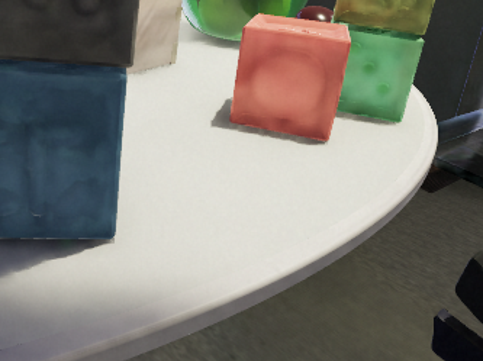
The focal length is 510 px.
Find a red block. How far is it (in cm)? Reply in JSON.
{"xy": [277, 77], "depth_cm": 26.4}
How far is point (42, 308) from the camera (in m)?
0.128
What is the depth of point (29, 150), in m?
0.144
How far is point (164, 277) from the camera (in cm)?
14.5
